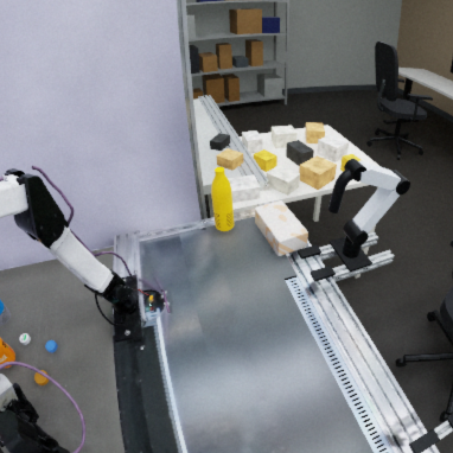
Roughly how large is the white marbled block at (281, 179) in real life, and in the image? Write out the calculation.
Actual span ≈ 13.7 cm
Endpoints: (266, 173), (298, 186)
Span in the image = √((298 − 266)² + (186 − 173)²) = 35 px
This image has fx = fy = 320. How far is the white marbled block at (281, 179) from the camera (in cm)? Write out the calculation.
Depth = focal length × actual span / span in the image = 320 × 13.7 / 35 = 125.3 cm
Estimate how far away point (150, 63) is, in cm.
71.8
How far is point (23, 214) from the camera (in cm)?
43.9
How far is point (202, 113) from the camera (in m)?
1.87
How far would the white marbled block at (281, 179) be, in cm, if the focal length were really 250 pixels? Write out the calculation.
Depth = focal length × actual span / span in the image = 250 × 13.7 / 35 = 97.9 cm
